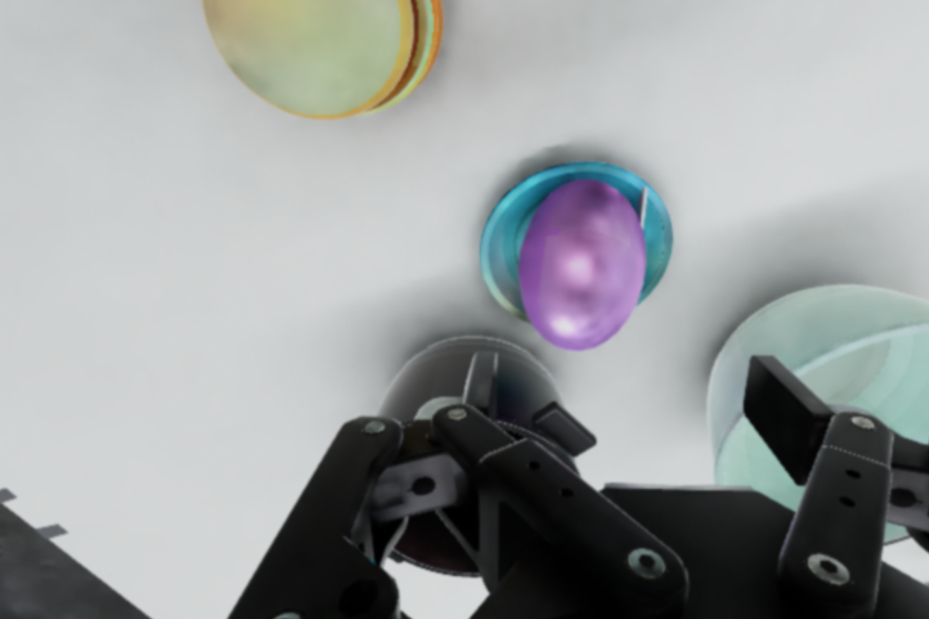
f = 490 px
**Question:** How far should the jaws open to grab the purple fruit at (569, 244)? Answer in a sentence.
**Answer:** In reality, the purple fruit at (569, 244) is 0.057 m wide.

